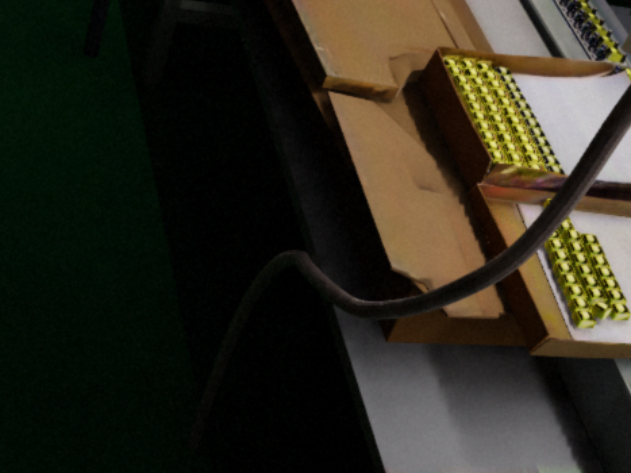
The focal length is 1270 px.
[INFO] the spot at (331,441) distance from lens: 8 ft
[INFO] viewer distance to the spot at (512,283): 5 ft
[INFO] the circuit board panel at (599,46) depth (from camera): 7 ft
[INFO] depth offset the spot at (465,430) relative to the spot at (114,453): -2 ft
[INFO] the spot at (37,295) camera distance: 8 ft
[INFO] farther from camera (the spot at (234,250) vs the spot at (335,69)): the spot at (234,250)
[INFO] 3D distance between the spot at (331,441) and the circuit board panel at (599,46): 3 ft
